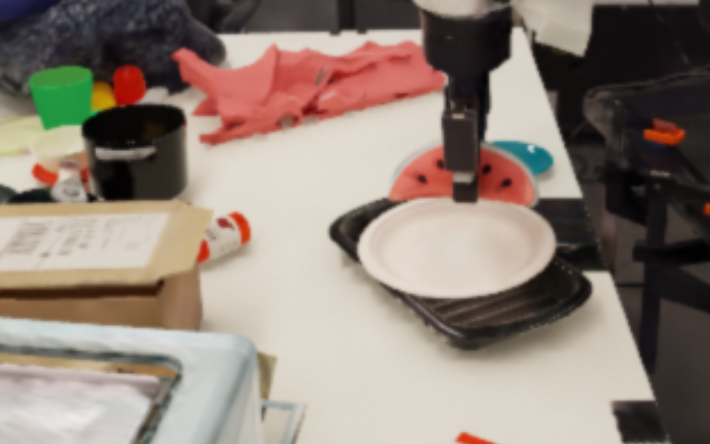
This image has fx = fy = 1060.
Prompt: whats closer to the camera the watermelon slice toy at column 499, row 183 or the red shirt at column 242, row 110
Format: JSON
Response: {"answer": "watermelon slice toy"}

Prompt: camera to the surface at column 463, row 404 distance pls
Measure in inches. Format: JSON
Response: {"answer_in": 32.6}

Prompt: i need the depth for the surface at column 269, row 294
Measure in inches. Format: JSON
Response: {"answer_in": 38.4}

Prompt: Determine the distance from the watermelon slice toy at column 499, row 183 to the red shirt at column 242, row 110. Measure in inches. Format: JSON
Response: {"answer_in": 18.1}

